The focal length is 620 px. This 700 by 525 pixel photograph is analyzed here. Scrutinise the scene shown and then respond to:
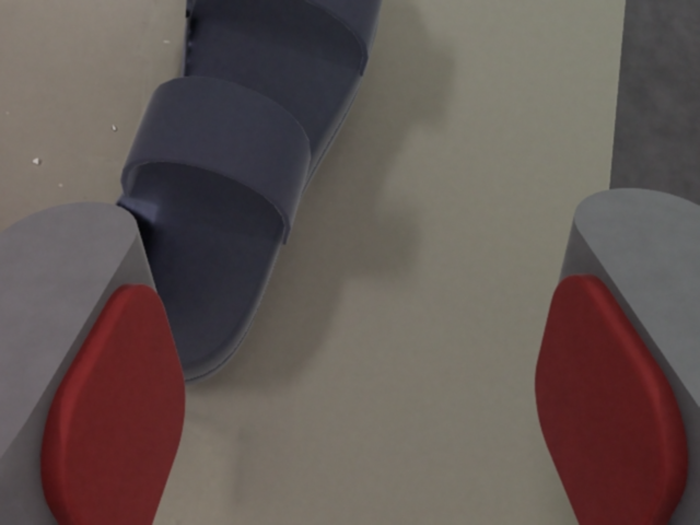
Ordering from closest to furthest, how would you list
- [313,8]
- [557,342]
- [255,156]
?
[557,342] → [255,156] → [313,8]

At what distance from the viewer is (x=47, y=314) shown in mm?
71

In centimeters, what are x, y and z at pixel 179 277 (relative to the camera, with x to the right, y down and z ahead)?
(-7.4, 0.6, 26.9)

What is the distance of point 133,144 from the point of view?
0.813 ft

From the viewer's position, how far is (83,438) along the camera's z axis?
6.5cm

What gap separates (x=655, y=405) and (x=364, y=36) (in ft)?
0.882

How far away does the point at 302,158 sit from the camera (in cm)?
26.4

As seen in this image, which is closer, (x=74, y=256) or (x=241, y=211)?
(x=74, y=256)

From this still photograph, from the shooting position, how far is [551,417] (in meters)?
0.089

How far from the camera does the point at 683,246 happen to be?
0.077 metres

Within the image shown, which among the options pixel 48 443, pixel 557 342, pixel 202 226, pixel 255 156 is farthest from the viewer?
pixel 202 226

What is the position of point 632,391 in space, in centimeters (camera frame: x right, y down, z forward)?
(3.0, 1.4, 6.5)

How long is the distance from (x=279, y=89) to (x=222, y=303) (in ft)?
0.367

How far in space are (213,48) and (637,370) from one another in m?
0.285

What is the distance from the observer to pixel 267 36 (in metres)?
0.313

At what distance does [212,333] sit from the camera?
0.870ft

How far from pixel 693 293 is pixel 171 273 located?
23.0 centimetres

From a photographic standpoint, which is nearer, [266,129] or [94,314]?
[94,314]

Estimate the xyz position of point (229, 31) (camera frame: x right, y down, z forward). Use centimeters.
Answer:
(-6.1, -11.6, 31.0)

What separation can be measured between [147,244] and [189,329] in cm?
4.2

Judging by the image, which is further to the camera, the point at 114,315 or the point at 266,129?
the point at 266,129

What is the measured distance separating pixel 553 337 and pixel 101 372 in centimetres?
5.8

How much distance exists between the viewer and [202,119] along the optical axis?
233 mm
